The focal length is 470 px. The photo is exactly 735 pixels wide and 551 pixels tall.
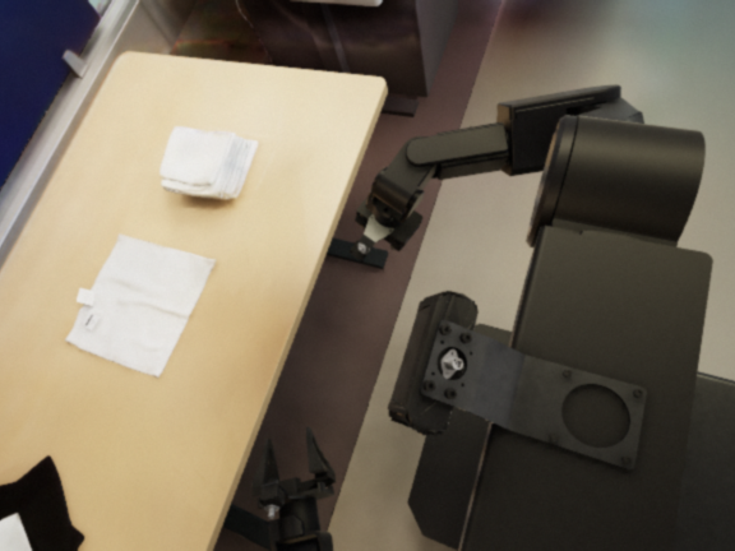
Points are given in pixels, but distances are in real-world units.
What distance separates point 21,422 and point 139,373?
32.3 centimetres

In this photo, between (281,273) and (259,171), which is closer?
(281,273)

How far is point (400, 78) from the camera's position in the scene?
6.453ft

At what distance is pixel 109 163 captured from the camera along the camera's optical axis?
1.28 m

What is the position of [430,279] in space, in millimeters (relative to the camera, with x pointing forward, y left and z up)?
(1755, -232, -17)

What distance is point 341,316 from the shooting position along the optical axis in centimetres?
177.7

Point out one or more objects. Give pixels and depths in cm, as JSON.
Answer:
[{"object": "white towel", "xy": [129, 315], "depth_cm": 109.6}, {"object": "folded towel", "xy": [203, 158], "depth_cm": 112.3}]

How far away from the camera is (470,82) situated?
6.608ft

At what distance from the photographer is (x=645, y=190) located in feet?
1.20

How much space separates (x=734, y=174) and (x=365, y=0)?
1372mm

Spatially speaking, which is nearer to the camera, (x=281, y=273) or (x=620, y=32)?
(x=281, y=273)

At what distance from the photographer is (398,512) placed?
1514 millimetres

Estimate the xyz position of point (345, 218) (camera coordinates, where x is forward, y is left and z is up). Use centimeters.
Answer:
(191.7, 9.4, 23.2)

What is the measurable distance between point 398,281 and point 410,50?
0.88 metres

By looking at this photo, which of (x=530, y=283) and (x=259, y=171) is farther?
(x=259, y=171)

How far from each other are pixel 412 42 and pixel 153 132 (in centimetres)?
101.6

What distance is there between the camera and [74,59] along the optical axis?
1314 mm

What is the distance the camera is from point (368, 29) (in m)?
1.77
